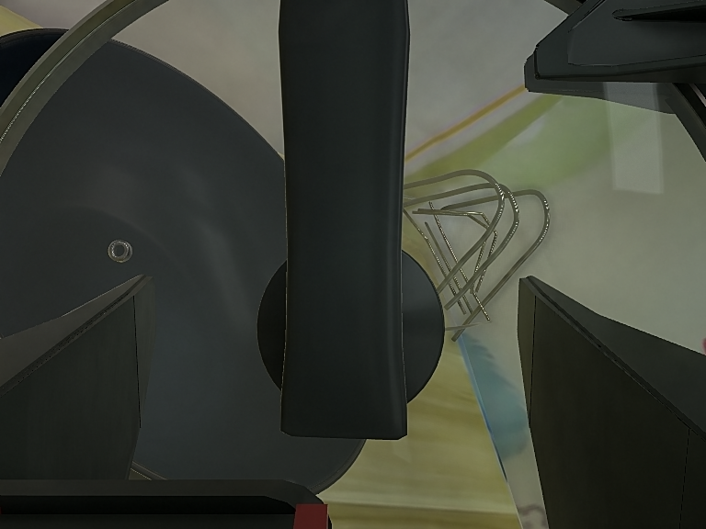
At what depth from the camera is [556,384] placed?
0.121 metres

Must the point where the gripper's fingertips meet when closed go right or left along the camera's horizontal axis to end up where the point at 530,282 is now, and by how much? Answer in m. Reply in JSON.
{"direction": "right", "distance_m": 0.036}

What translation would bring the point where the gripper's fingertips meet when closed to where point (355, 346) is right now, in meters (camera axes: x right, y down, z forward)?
(0.003, 0.007, 0.062)

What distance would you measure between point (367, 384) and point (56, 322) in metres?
0.112

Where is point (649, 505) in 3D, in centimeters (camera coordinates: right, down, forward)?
(3.4, 2.8, 8.8)

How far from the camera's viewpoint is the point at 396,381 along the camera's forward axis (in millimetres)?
213

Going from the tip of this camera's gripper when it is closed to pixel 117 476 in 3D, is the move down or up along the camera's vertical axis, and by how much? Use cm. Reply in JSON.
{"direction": "down", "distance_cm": 1.9}

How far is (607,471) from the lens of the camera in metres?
0.100

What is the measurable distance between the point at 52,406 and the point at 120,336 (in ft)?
0.084

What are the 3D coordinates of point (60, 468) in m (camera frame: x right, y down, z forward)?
(-0.040, 0.028, 0.105)

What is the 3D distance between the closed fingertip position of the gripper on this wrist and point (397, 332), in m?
0.066

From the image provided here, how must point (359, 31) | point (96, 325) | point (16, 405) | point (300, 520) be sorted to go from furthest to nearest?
point (359, 31), point (96, 325), point (16, 405), point (300, 520)

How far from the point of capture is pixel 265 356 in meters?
0.254

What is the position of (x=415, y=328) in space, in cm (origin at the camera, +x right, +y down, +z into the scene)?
(2.1, 2.1, 25.1)

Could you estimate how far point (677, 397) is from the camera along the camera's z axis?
8.5 centimetres

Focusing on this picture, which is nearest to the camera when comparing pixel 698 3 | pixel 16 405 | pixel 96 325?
pixel 16 405

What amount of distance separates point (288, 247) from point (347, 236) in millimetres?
17

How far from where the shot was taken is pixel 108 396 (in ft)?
0.400

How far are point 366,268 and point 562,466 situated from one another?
4.00 inches

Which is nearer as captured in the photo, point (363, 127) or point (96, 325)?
point (96, 325)

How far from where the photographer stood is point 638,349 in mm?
101

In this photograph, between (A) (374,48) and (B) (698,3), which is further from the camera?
(B) (698,3)

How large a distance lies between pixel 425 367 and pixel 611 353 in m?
0.154

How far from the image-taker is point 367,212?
0.211 metres

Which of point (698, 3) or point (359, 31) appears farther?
point (698, 3)

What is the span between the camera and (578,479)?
11.2 cm

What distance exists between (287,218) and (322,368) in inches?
1.70
